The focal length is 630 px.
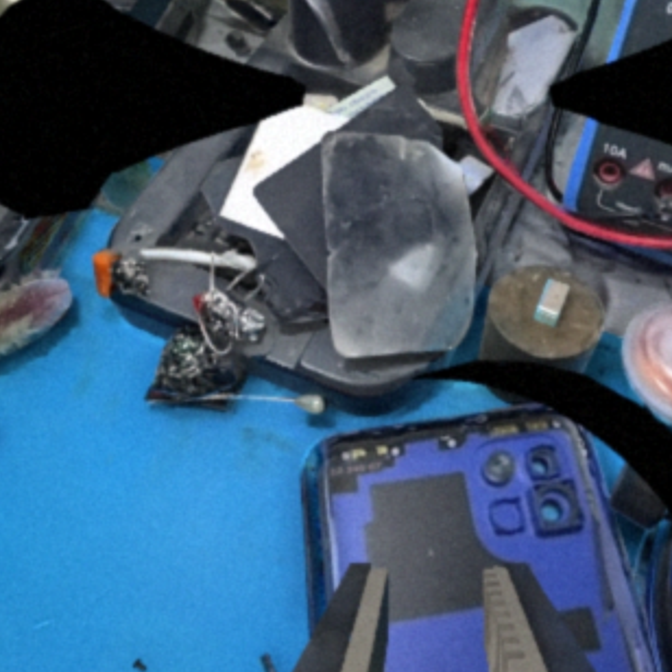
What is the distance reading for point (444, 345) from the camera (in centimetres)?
17.2

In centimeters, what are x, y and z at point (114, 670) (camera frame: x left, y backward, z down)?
(5.1, -16.7, 8.0)

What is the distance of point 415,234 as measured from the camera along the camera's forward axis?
184mm

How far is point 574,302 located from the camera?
16.6 cm

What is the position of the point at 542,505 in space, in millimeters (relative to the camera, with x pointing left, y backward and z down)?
(-58, -170, 46)

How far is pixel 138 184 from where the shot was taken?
0.742 ft

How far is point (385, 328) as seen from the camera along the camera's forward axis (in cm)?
17.5

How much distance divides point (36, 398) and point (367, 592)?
146 millimetres

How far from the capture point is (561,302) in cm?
16.2

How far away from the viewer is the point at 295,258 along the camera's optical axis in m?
0.189

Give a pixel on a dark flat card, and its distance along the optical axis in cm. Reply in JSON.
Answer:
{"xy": [300, 302], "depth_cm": 18.4}

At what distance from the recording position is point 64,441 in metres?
0.198

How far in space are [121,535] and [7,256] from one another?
0.088 m

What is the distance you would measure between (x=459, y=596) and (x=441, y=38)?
7.02 inches
